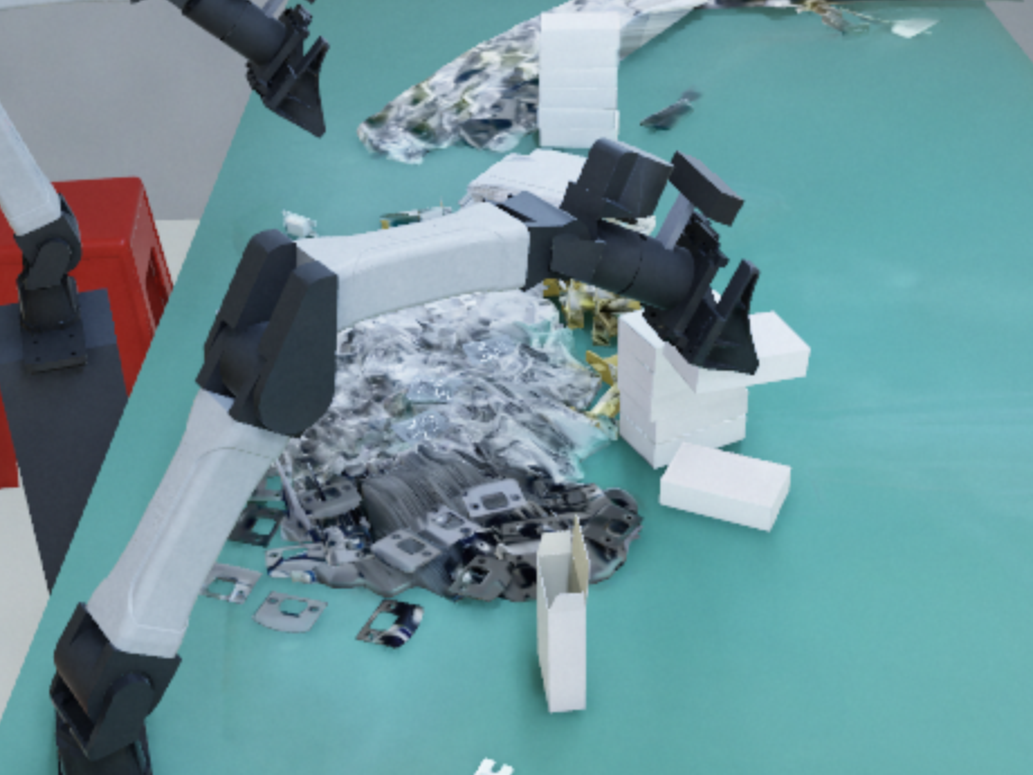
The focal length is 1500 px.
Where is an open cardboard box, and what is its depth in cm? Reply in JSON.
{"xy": [564, 661], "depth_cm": 122.1}
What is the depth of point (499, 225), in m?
1.164
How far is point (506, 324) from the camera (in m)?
1.688
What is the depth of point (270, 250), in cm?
108.8
